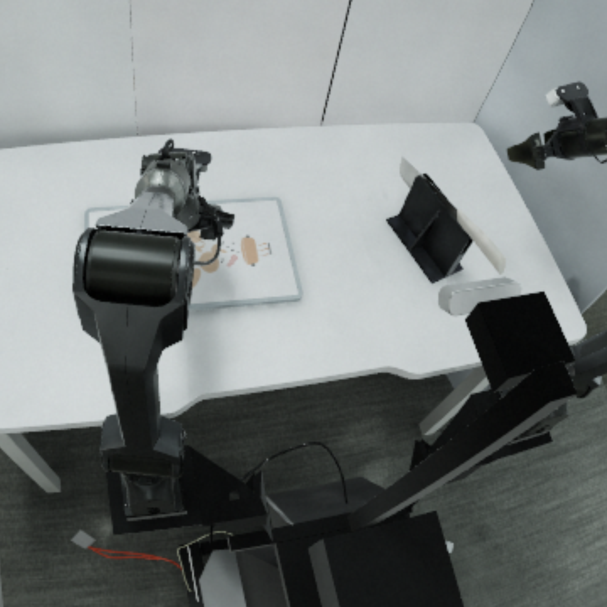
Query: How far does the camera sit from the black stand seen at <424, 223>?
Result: Roughly 1067 mm.
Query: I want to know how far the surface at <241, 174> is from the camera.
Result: Roughly 1122 mm.
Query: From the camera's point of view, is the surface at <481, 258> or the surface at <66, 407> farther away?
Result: The surface at <481, 258>.
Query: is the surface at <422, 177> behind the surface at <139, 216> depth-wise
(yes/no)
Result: Yes.
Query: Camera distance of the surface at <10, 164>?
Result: Roughly 1040 mm.
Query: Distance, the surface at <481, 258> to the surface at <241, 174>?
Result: Roughly 499 mm.
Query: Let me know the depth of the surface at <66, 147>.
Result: Roughly 1085 mm.
